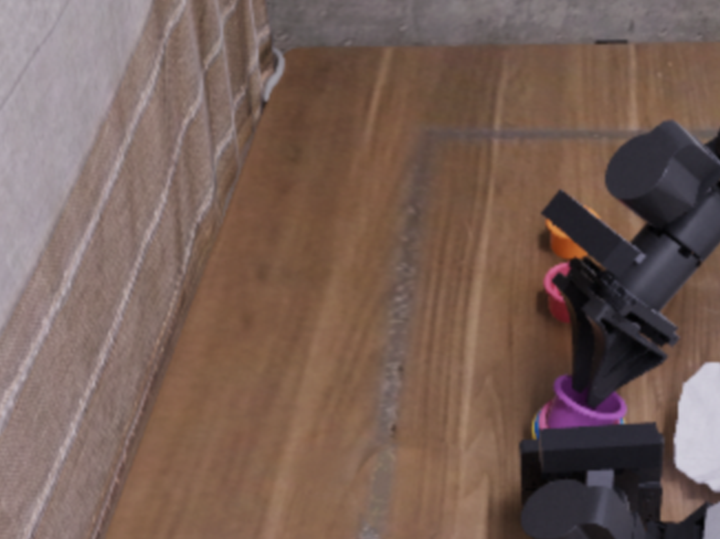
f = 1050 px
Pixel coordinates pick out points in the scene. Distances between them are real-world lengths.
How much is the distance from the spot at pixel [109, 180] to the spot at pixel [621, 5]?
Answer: Roughly 0.83 m
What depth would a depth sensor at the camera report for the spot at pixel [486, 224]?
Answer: Roughly 1.29 m
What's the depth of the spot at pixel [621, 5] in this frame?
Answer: Roughly 1.54 m
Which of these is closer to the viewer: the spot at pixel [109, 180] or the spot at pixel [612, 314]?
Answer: The spot at pixel [612, 314]
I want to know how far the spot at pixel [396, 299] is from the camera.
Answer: Roughly 1.21 m
